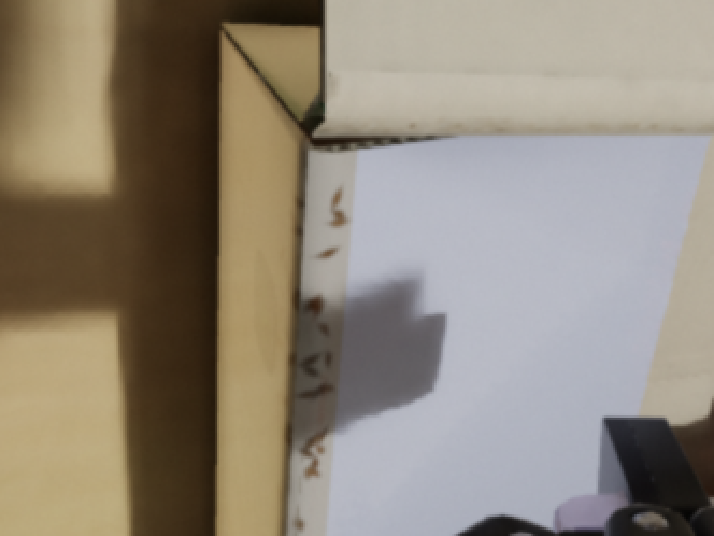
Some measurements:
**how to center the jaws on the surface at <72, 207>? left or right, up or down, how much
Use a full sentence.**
Lining the jaws up with the surface at <72, 207> requires a translation of 0.138 metres left and 0.033 metres up.

